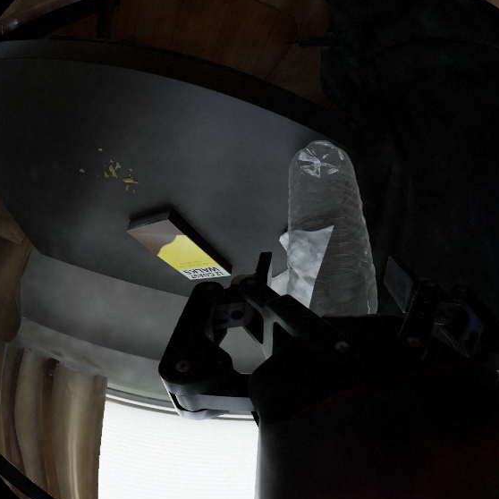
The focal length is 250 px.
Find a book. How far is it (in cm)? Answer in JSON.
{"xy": [164, 228], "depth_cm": 30.8}
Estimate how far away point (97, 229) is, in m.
0.35
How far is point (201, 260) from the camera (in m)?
0.39
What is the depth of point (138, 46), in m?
0.28
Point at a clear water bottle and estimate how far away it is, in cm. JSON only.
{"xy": [333, 208], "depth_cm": 16.1}
